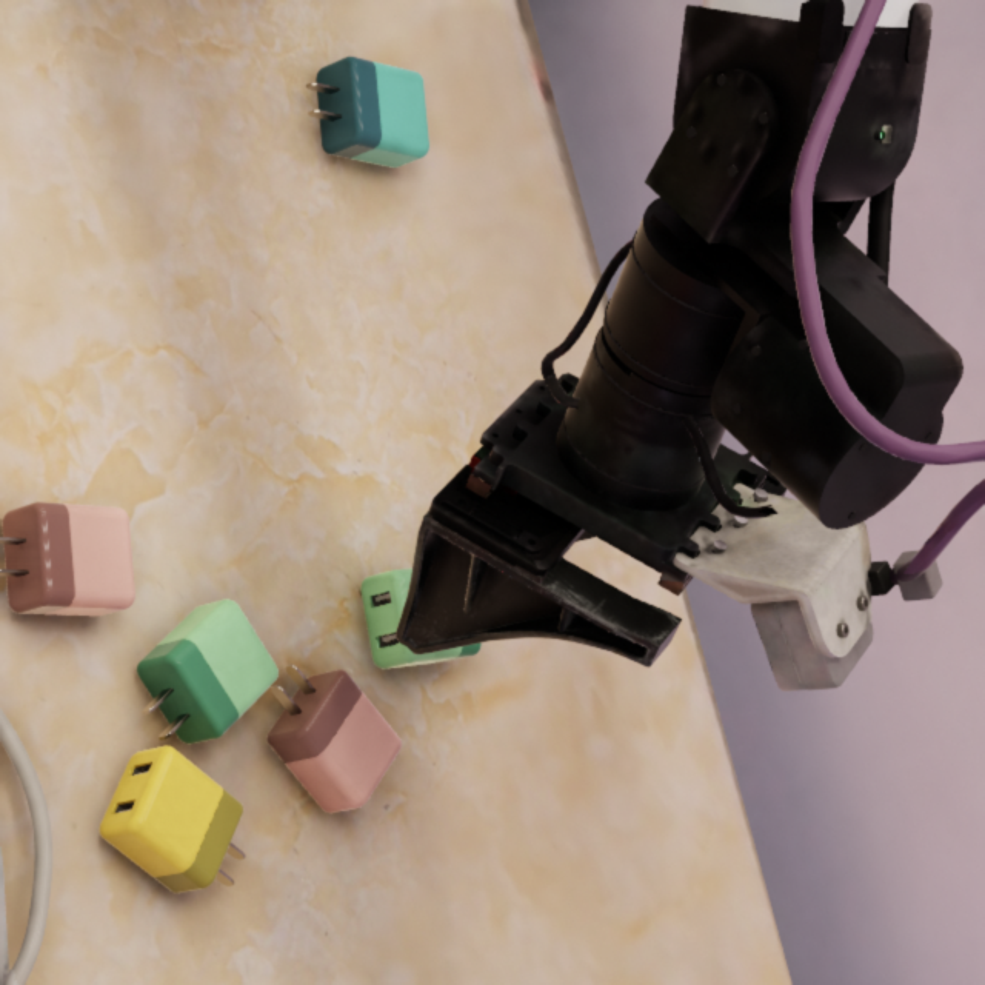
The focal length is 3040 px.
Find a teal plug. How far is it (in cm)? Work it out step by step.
Position in the image: (391, 100)
Edges: (317, 101), (427, 123)
Apparent size = sqrt((427 - 317)^2 + (123 - 101)^2) = 112 px
Physical size ≈ 5.2 cm
Depth = focal length * physical size / apparent size = 3040 * 5.2 / 112 = 141.1 cm
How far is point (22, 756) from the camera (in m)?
1.160
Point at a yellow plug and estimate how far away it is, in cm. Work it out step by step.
Position in the image: (190, 827)
Edges: (120, 778), (222, 859)
Apparent size = sqrt((222 - 120)^2 + (859 - 778)^2) = 130 px
Physical size ≈ 5.2 cm
Depth = focal length * physical size / apparent size = 3040 * 5.2 / 130 = 121.6 cm
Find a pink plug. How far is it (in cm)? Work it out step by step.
Position in the image: (345, 767)
Edges: (287, 766), (369, 698)
Apparent size = sqrt((369 - 287)^2 + (766 - 698)^2) = 107 px
Physical size ≈ 4.5 cm
Depth = focal length * physical size / apparent size = 3040 * 4.5 / 107 = 127.9 cm
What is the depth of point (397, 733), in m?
1.337
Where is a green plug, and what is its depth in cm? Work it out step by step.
Position in the image: (208, 648)
Edges: (163, 715), (253, 628)
Apparent size = sqrt((253 - 163)^2 + (715 - 628)^2) = 125 px
Physical size ≈ 5.2 cm
Depth = focal length * physical size / apparent size = 3040 * 5.2 / 125 = 126.5 cm
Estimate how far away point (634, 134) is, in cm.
153.4
